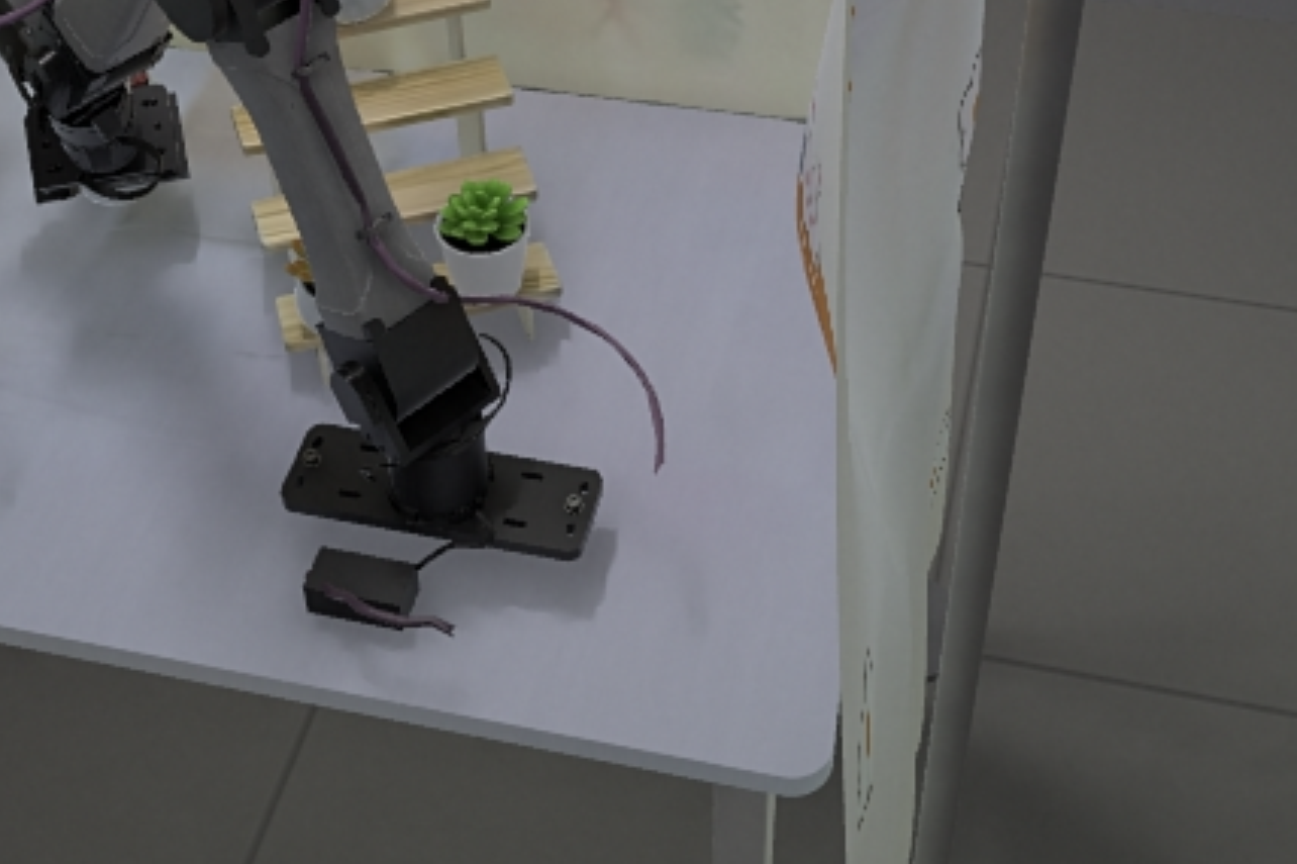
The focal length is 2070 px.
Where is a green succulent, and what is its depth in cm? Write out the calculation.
Position in the image: (498, 234)
Endpoints: (437, 237), (527, 237)
Span in the image = 527 - 437 = 90 px
Actual span ≈ 6.2 cm
Depth = focal length * actual span / span in the image = 2070 * 6.2 / 90 = 142.6 cm
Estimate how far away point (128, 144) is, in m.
1.443
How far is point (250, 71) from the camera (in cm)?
115.1
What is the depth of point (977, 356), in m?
2.482
